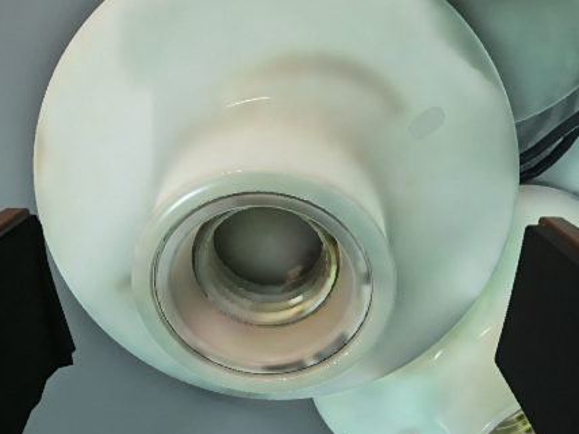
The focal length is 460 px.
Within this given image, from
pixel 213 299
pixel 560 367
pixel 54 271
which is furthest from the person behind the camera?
pixel 54 271

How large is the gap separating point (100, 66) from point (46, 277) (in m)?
0.059

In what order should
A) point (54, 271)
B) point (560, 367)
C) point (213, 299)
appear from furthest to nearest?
point (54, 271) → point (213, 299) → point (560, 367)

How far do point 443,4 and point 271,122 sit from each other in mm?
51

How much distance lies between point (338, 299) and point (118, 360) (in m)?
0.098

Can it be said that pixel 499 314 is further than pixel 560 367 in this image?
Yes

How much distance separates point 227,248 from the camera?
11.0 cm

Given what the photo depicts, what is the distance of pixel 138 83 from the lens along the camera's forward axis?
4.03 inches

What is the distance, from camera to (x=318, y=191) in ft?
0.247

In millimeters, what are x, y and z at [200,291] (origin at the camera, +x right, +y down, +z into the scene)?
(-19, 16, 98)

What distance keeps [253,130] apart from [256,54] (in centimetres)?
1.9

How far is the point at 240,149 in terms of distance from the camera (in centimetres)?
8.4

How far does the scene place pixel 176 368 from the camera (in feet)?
0.454

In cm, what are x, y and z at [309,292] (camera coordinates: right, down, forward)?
(0.4, 1.7, 10.2)

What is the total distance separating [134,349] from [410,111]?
0.349 feet

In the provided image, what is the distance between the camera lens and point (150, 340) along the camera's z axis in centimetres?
13.4

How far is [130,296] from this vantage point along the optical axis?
0.126 meters

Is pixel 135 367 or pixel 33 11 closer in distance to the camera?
pixel 33 11

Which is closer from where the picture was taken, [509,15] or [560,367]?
[560,367]

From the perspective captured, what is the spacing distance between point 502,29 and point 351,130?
5.4 cm

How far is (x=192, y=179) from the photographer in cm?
7.7

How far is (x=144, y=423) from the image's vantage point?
6.47 inches

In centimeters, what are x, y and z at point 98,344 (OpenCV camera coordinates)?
(-6.7, 4.4, 14.9)
